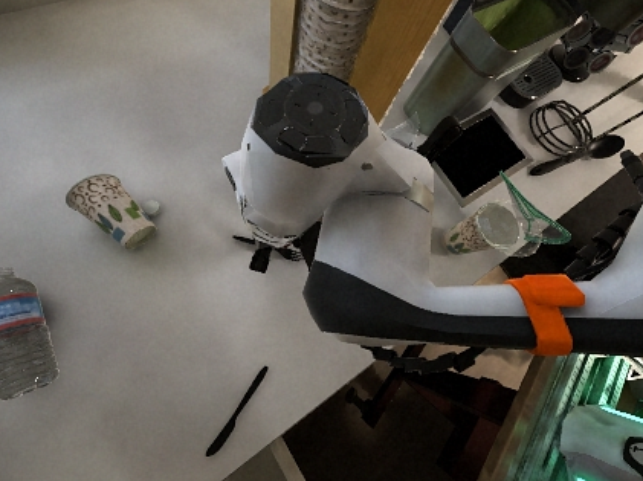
Q1. Am I right that the patterned paper cup seen at (106, 199) is wider than 0.05 metres? Yes or no?
A1. yes

Q2. Which is farther away in this picture, the clear plastic bottle seen at (12, 327) or the bin seen at (481, 63)?
A2. the bin

